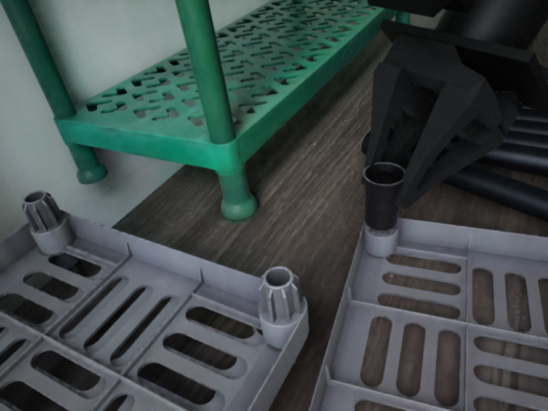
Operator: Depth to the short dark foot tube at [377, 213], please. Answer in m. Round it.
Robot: 0.29 m
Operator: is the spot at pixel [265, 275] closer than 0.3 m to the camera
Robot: yes
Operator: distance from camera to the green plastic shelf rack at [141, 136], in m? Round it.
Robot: 0.37 m
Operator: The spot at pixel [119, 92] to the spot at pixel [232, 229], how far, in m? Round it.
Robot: 0.23 m
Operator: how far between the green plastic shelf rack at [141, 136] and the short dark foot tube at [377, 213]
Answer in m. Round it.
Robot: 0.20 m
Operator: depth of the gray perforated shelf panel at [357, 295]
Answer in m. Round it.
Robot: 0.29 m
